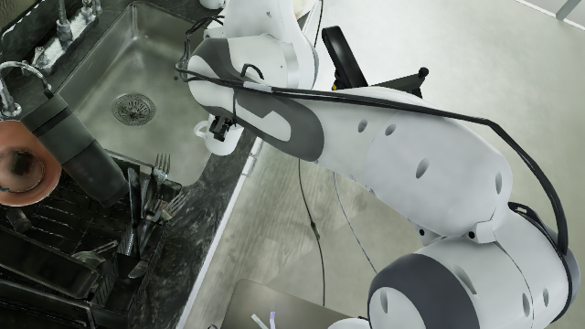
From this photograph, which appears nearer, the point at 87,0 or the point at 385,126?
the point at 385,126

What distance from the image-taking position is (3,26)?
740mm

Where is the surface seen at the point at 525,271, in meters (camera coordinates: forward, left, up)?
(0.399, -0.195, -0.090)

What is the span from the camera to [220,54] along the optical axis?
581 millimetres

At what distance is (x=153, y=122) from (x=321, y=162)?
947 mm

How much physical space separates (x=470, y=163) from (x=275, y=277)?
1634 millimetres

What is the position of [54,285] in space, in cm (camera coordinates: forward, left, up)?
(69.9, 35.0, -17.8)

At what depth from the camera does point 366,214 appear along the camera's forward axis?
2239 mm

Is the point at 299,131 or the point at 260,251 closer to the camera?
the point at 299,131

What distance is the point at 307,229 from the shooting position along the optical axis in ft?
6.919

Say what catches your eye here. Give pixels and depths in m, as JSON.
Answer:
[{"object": "black tumbler", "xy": [94, 158], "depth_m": 0.838}, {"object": "table knife", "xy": [137, 200], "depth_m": 0.832}, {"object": "black tray", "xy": [74, 280], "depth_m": 0.708}, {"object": "fork", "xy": [169, 213], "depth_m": 0.859}]

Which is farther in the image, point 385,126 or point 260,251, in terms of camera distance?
point 260,251

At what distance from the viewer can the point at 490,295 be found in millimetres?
375

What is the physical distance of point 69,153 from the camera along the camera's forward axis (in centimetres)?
81.8

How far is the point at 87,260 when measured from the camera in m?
0.835

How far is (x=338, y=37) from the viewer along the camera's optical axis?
0.892m

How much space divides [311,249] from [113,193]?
1303mm

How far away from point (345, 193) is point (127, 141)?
4.030 feet
